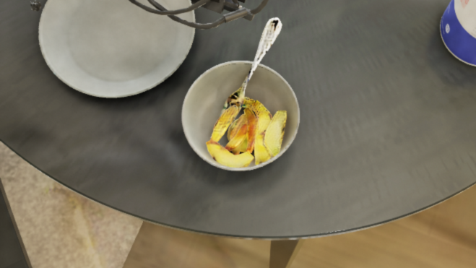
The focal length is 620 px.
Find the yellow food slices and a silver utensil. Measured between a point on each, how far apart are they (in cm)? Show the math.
Yellow food slices: pixel (266, 143), depth ≈ 74.0 cm
Silver utensil: pixel (265, 42), depth ≈ 73.4 cm
Offset across the image ≈ 12.0 cm
Depth offset = 74.0 - 73.4 = 0.6 cm
Straight-line distance = √(offset across the image² + depth offset²) = √(12.0² + 0.6²) = 12.0 cm
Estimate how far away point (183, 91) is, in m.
0.804
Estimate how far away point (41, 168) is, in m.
0.763
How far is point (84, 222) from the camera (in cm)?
149.3
